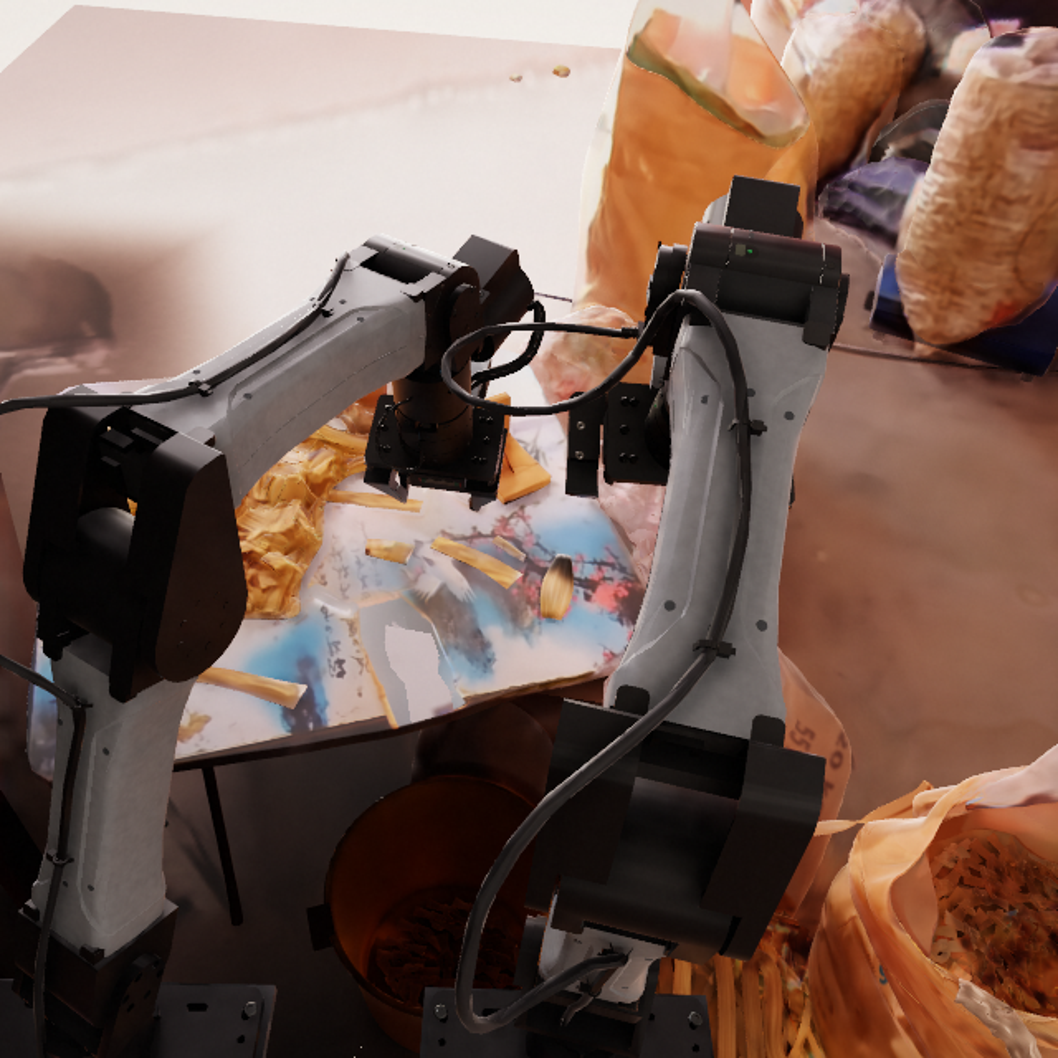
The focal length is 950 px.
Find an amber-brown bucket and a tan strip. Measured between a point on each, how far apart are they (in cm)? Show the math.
Amber-brown bucket: at (402, 830), depth ≈ 114.6 cm
Tan strip: at (387, 501), depth ≈ 108.2 cm
Difference in the image plane ≈ 39.4 cm
Depth difference = 114.6 - 108.2 = 6.4 cm
Distance = sqrt(difference in the image plane^2 + depth difference^2) = sqrt(39.4^2 + 6.4^2) = 39.9 cm
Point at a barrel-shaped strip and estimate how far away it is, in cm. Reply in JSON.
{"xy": [562, 572], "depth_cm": 102.0}
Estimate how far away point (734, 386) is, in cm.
37.5
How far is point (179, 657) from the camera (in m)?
0.469
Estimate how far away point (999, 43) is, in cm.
190.8
